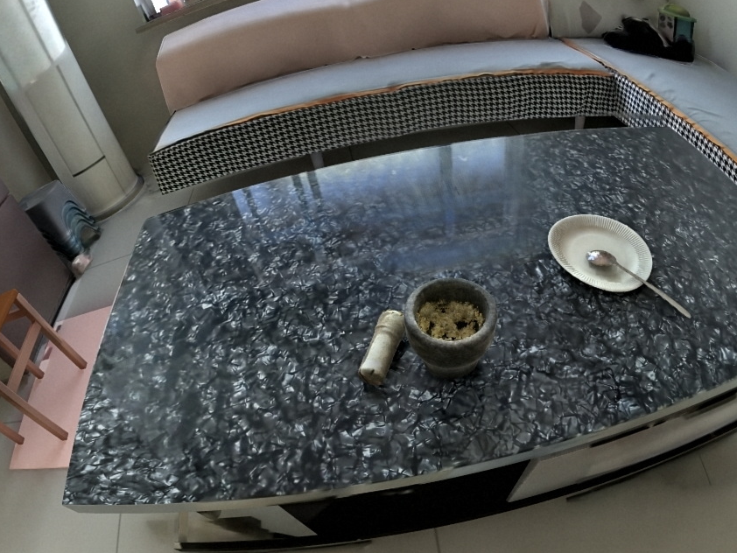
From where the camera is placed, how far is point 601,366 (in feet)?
1.600

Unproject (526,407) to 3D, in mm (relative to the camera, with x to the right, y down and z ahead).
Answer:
(195, 153, 467)

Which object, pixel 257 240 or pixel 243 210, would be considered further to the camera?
pixel 243 210

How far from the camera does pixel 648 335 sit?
1.660 feet

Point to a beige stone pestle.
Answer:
[379,360]

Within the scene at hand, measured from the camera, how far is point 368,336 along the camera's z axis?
579 mm

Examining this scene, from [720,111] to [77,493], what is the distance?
209.9cm

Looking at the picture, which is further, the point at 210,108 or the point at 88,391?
the point at 210,108

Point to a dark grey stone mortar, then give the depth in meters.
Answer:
(427, 302), 0.510 meters

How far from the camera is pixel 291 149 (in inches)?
58.93

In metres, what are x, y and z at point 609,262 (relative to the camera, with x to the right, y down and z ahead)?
(0.378, -0.033, 0.586)

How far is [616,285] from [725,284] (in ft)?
0.778

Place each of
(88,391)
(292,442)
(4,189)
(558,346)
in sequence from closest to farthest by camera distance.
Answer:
(292,442)
(558,346)
(88,391)
(4,189)

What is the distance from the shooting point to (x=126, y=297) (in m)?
0.735

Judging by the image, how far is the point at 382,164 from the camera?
903 millimetres

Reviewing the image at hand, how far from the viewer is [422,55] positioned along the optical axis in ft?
5.432

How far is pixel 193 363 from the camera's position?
590 millimetres

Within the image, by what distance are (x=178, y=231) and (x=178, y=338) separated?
1.069 ft

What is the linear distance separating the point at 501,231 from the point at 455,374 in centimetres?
30.3
